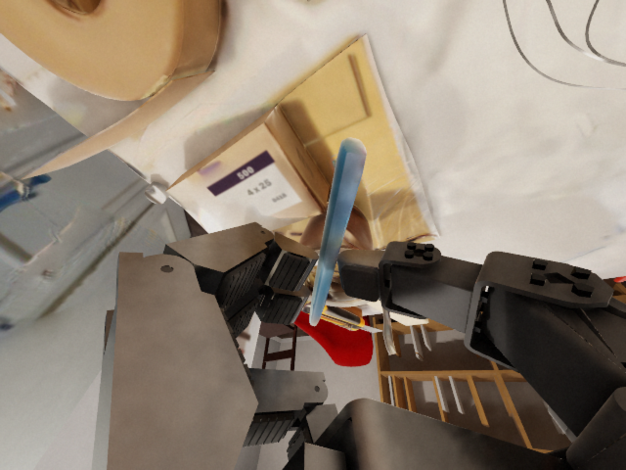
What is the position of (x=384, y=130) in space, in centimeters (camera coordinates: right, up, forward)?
(6.4, 9.3, 18.6)

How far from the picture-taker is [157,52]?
12.3 centimetres

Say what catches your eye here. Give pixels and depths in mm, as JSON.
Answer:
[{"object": "yellow black utility knife", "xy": [340, 313], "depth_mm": 387}, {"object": "blue pen", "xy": [341, 178], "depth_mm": 73}, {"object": "small cardboard box", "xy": [289, 193], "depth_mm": 193}, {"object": "small white cap", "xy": [154, 188], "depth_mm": 252}]

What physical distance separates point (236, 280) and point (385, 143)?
18.4 centimetres

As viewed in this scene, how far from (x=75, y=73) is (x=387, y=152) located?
233mm

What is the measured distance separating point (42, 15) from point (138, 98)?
48 millimetres

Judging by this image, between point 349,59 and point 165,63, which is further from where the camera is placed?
point 349,59

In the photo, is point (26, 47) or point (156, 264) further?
point (26, 47)

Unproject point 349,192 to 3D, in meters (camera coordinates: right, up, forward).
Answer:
(0.013, 0.016, 0.076)

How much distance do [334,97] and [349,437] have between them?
7.92 inches

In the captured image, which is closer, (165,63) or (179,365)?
(179,365)

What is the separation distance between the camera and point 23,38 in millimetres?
119

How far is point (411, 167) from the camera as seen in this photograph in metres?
0.208

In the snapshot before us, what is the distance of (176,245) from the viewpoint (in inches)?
2.61

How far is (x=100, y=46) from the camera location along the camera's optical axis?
12.1cm

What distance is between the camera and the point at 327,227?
0.094 meters

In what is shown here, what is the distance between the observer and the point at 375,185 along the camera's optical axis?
227mm

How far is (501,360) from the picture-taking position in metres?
0.078
